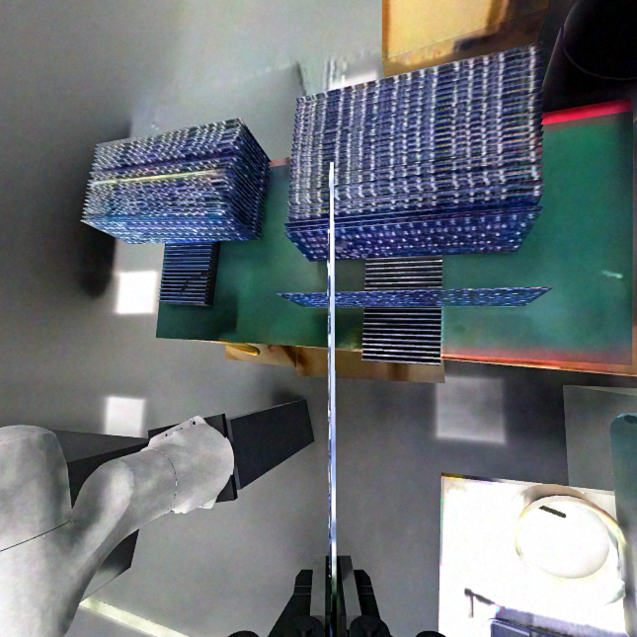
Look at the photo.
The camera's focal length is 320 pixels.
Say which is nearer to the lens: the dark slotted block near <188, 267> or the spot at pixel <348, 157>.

the spot at pixel <348, 157>

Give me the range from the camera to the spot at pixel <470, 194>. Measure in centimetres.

about 43.7 centimeters

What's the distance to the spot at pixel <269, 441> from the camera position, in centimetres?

about 79.3 centimeters

